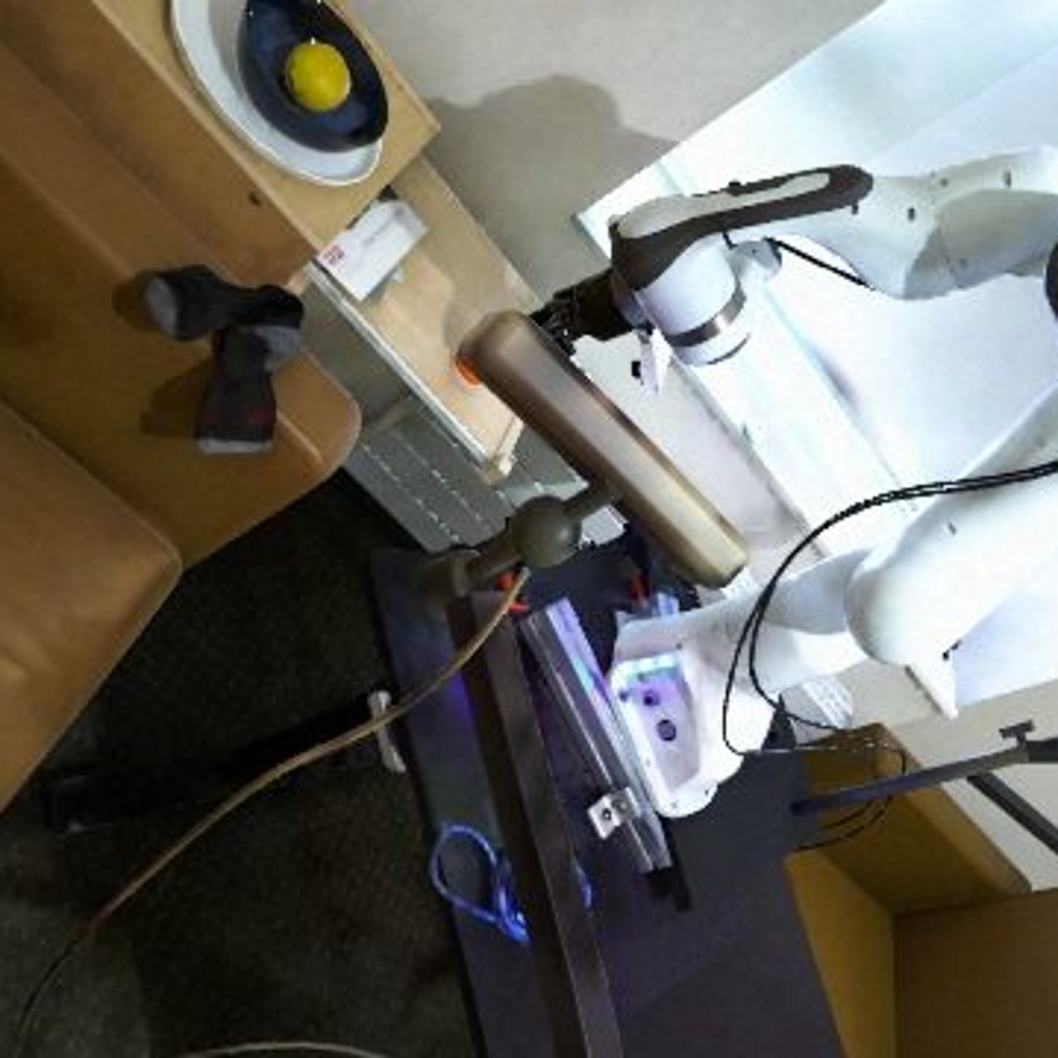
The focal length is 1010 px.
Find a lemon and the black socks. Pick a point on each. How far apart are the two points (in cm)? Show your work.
Lemon: pixel (312, 72), depth ≈ 107.0 cm
Black socks: pixel (186, 307), depth ≈ 92.0 cm
Gap in the image plane ≈ 29.1 cm
Depth gap = 107.0 - 92.0 = 15.0 cm
Straight-line distance = √(gap in the image plane² + depth gap²) = √(29.1² + 15.0²) = 32.7 cm
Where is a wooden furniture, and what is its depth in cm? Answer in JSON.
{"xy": [456, 301], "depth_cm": 131.6}
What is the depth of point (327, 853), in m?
1.653
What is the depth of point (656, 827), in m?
1.081
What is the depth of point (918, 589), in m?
0.864
